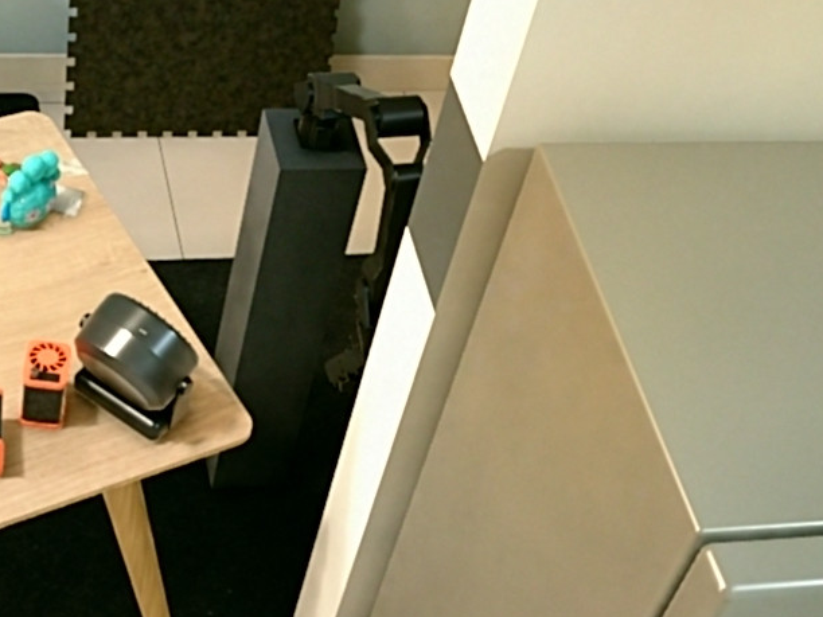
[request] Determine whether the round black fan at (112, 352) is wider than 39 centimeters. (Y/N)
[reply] N
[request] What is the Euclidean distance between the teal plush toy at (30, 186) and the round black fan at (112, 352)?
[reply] About 41 centimeters.
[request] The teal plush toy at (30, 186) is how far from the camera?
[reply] Its depth is about 254 centimeters.
